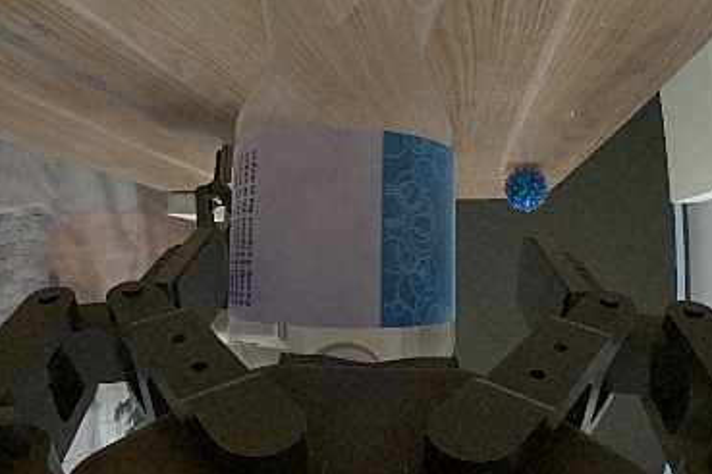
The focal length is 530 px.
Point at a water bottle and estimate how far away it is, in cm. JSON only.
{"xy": [309, 182], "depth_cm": 13.2}
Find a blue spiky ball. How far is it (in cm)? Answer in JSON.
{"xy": [529, 191], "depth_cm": 70.7}
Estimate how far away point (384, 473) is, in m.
0.062
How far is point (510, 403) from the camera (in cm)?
6.4
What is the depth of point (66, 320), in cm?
9.2
